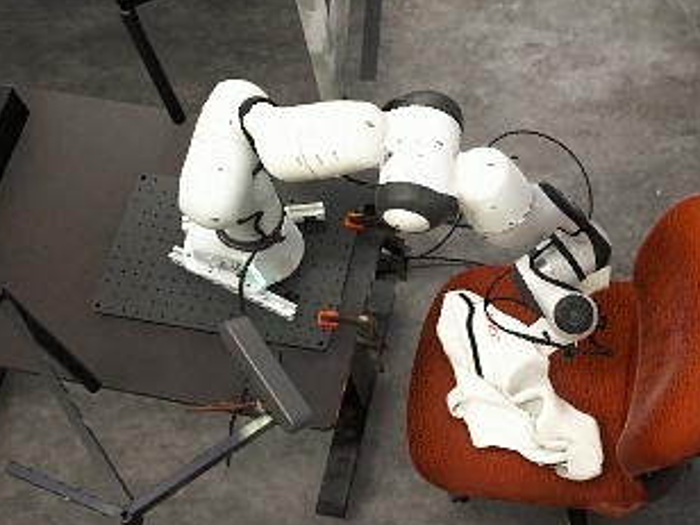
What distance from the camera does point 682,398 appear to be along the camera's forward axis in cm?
166.0

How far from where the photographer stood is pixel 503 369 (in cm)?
214.4

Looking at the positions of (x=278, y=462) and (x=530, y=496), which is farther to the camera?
(x=278, y=462)

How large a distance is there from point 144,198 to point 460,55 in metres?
1.315

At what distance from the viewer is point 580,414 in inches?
81.17

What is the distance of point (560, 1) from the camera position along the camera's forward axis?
3170 millimetres

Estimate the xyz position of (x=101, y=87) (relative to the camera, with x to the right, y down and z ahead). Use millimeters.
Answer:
(-723, -510, 3234)

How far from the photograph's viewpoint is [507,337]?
2.198 m

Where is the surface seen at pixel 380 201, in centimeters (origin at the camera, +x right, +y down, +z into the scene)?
(4.5, -8.8, 153.8)

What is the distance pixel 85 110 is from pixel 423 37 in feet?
4.045

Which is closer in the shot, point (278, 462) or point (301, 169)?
point (301, 169)

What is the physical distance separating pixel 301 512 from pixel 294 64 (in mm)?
1325

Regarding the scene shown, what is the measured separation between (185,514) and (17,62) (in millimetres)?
1504

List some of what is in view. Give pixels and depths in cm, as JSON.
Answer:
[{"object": "white cloth", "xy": [521, 417], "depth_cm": 208.6}]

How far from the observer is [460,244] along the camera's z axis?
2860 mm

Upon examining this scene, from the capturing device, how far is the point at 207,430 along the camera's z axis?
272.1 centimetres

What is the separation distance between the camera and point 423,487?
2.583 m

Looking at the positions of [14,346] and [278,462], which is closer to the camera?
[14,346]
